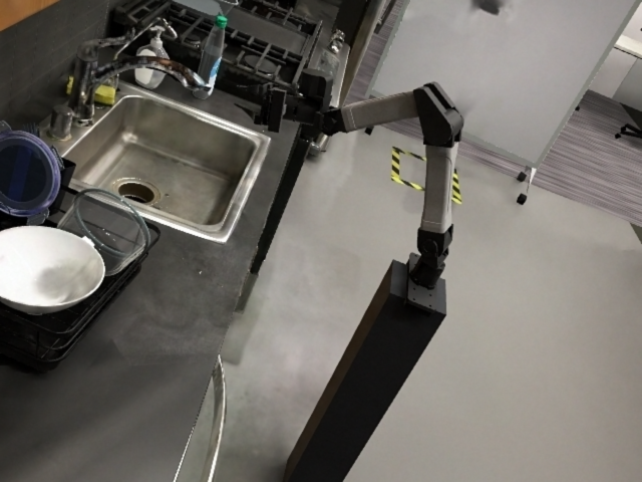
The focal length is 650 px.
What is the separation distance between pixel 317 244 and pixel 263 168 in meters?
1.424

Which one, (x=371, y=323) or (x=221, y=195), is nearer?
(x=371, y=323)

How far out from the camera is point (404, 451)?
2.241 meters

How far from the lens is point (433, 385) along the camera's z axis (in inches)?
101.00

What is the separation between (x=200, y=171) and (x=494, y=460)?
148.4cm

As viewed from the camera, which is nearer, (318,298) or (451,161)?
(451,161)

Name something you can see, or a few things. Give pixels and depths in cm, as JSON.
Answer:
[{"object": "faucet spout", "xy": [99, 74], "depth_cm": 146.5}, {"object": "clear dish soap bottle", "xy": [217, 45], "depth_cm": 177.1}, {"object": "curved metal handle", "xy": [207, 469], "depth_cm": 101.4}, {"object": "clear container", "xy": [116, 241], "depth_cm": 101.5}, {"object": "white bowl", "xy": [52, 266], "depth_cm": 102.0}]

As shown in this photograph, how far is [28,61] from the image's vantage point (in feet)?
4.750

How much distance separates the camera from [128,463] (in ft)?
2.909

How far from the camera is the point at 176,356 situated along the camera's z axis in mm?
1065

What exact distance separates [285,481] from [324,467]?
165mm

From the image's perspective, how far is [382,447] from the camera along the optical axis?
222.1 centimetres

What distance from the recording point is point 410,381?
2537 mm

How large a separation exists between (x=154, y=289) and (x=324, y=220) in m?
2.119

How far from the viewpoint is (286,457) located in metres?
2.051

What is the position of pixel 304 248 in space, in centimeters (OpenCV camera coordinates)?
(-7.6, 3.5, 300.1)

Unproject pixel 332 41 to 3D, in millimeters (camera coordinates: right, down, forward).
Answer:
(42, -729, 2386)

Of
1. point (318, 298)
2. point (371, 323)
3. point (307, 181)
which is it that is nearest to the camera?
point (371, 323)
